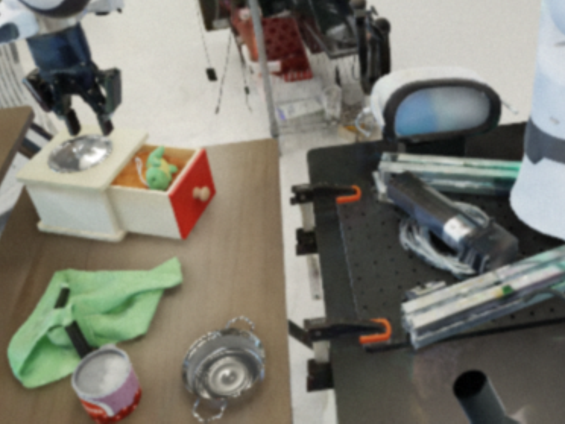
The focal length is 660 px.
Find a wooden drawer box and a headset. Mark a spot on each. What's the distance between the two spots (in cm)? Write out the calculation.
Wooden drawer box: pixel (56, 195), depth ≈ 98.6 cm
Headset: pixel (468, 101), depth ≈ 100.7 cm
Difference across the image ≈ 63.9 cm
Depth difference = 100.7 - 98.6 = 2.1 cm
Total distance = √(difference across the image² + depth difference²) = √(63.9² + 2.1²) = 63.9 cm
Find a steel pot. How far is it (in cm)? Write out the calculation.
Pixel: (228, 380)
Opposite edges: (188, 390), (262, 346)
Size in pixels = √((262 - 188)² + (390 - 346)²) = 86 px
Real size ≈ 9.8 cm
Depth = focal length · real size / size in pixels = 660 · 9.8 / 86 = 75.2 cm
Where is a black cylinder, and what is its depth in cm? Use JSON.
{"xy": [454, 224], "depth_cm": 86.5}
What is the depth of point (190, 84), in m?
2.87
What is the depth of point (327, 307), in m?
0.86
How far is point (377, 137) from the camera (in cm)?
242.5
